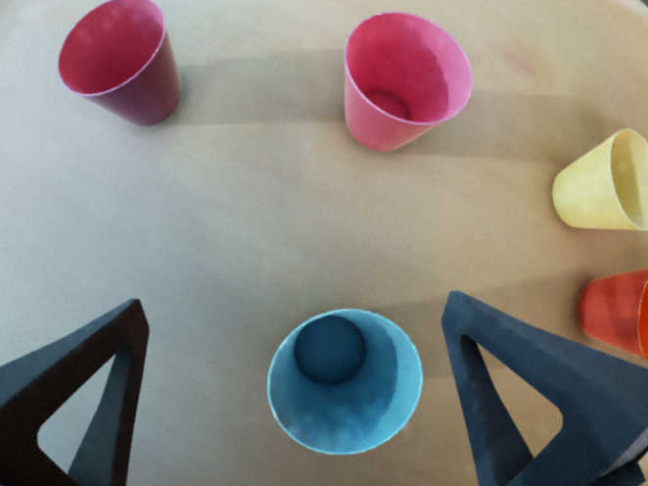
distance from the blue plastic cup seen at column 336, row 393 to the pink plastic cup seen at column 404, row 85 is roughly 22.4 cm
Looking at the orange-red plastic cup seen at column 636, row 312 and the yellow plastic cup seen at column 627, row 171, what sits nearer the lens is the orange-red plastic cup.
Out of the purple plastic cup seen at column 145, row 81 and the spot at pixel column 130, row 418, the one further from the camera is the purple plastic cup seen at column 145, row 81.
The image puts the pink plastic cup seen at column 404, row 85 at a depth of 24.7 cm.
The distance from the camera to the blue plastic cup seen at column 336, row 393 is 22.9 cm.
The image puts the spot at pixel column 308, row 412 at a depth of 19.5 cm.
